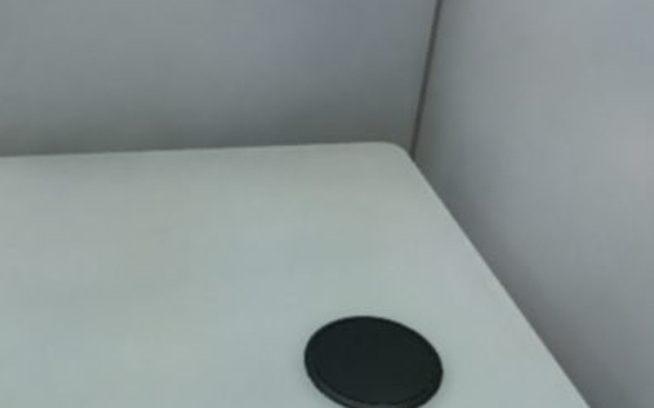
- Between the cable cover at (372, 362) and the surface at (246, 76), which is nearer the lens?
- the cable cover at (372, 362)
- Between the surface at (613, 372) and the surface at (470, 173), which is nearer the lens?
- the surface at (613, 372)
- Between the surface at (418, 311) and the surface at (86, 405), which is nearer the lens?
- the surface at (86, 405)
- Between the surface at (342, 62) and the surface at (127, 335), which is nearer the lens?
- the surface at (127, 335)
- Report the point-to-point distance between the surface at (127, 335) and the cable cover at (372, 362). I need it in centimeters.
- 10.5 cm
